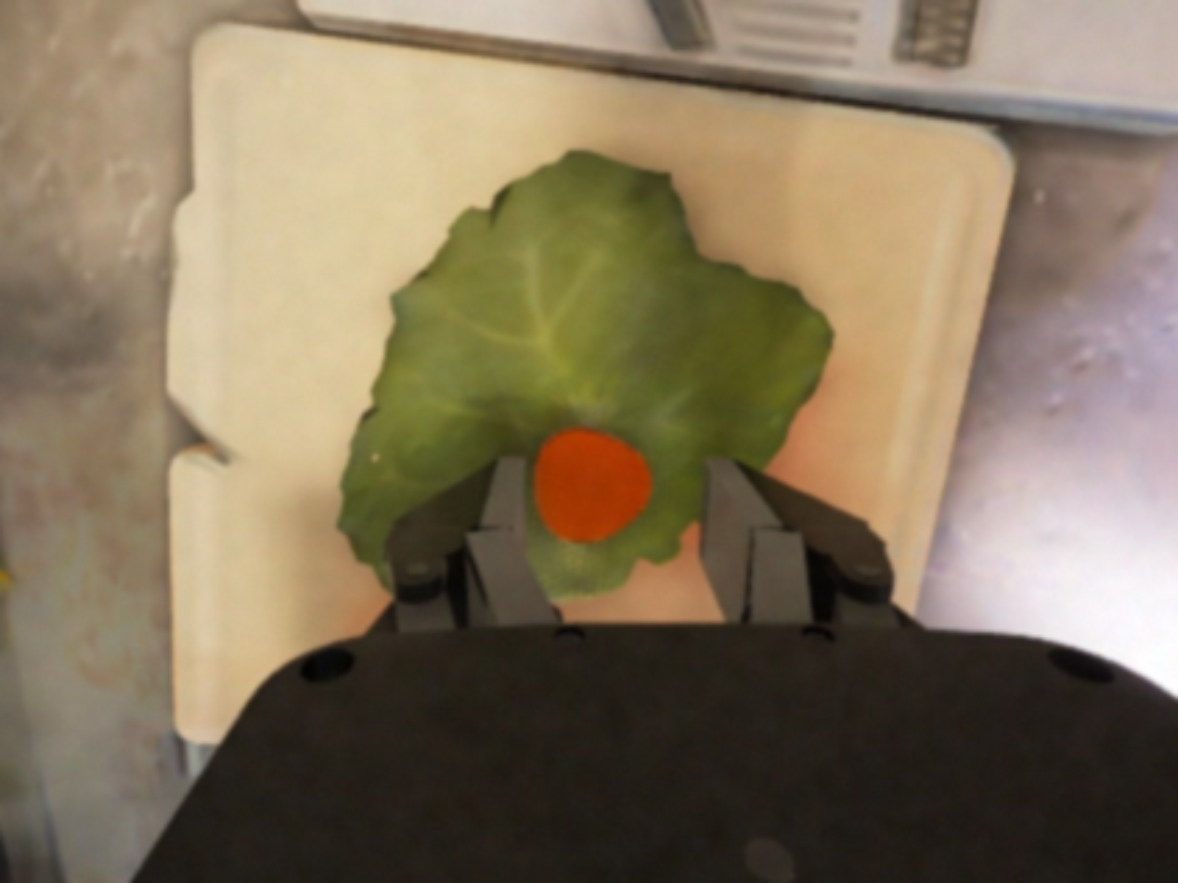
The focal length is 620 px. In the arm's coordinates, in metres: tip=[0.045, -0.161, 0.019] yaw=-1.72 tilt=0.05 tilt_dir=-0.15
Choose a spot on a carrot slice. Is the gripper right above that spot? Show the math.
Carrot slice: pixel (583, 466)
Spot straight below the gripper: (609, 490)
Gap right in the image: about -0.007 m
Gap up in the image: about 0.006 m
Image right, in the arm's axes = (cos(yaw), sin(yaw)) = (cos(-1.72), sin(-1.72)) = (-0.149, -0.989)
Image up, in the arm's axes = (-sin(yaw), cos(yaw)) = (0.989, -0.149)
Move = gap right * image right + gap up * image up = -0.007 * (-0.149, -0.989) + 0.006 * (0.989, -0.149) = (0.007, 0.006) m
Target = tip + move = (0.045, -0.161) + (0.007, 0.006) = (0.052, -0.155) m
Distance to move = sqrt(0.007^2 + 0.006^2) = 0.009 m
Lined up (within 0.02 m)? 0.009 < 0.02, so yes
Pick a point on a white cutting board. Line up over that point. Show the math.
White cutting board: pixel (307, 168)
Spot straight below the gripper: (609, 490)
Gap right in the image: about -0.076 m
Gap up in the image: about 0.082 m
Image right, in the arm's axes = (cos(yaw), sin(yaw)) = (cos(-1.72), sin(-1.72)) = (-0.149, -0.989)
Image up, in the arm's axes = (-sin(yaw), cos(yaw)) = (0.989, -0.149)
Move = gap right * image right + gap up * image up = -0.076 * (-0.149, -0.989) + 0.082 * (0.989, -0.149) = (0.092, 0.063) m
Target = tip + move = (0.045, -0.161) + (0.092, 0.063) = (0.137, -0.098) m
Distance to move = sqrt(0.092^2 + 0.063^2) = 0.112 m
Lined up to begin with (within 0.02 m)? 0.112 >= 0.02, so no
